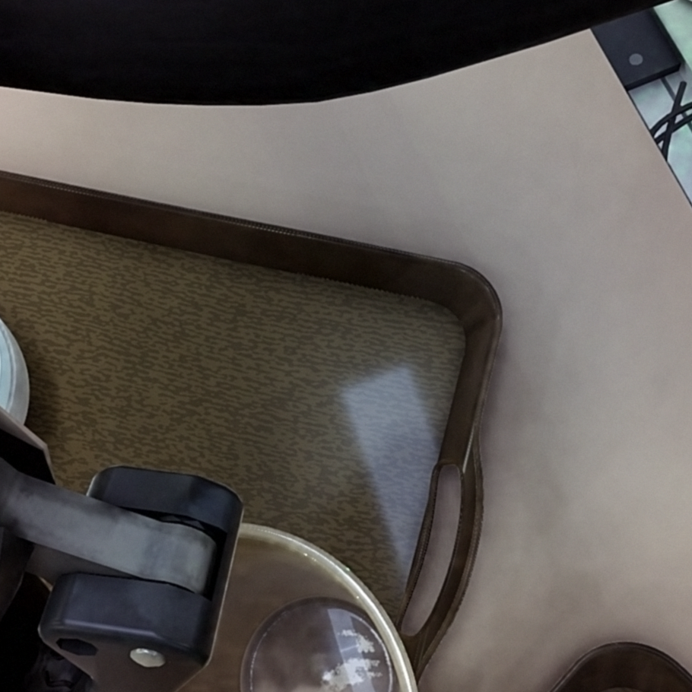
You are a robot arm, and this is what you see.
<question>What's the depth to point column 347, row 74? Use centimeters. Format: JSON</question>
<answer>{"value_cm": 13.9}</answer>
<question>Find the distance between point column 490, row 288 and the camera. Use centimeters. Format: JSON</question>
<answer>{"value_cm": 43.1}</answer>
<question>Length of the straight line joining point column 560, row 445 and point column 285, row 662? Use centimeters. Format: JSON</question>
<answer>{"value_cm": 18.0}</answer>
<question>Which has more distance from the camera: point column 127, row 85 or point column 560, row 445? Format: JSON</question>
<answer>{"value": "point column 560, row 445"}</answer>
